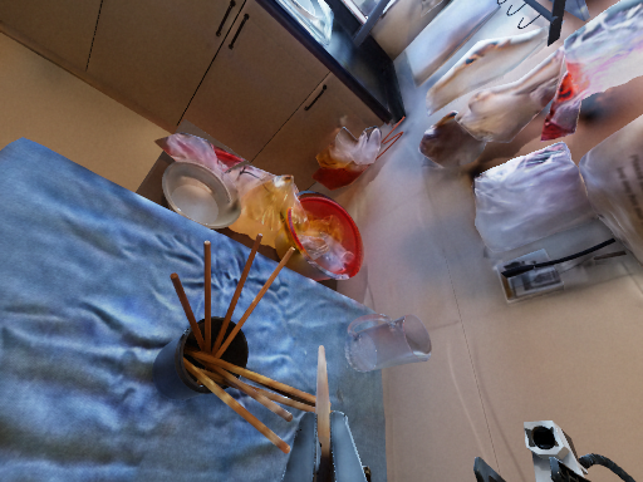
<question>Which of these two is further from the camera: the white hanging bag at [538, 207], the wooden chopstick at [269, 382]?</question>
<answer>the white hanging bag</answer>
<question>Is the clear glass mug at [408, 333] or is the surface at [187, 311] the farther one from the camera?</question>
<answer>the clear glass mug at [408, 333]</answer>
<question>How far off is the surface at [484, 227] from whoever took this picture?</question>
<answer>673 mm</answer>
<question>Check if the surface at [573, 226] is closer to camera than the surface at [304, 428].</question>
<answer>no</answer>
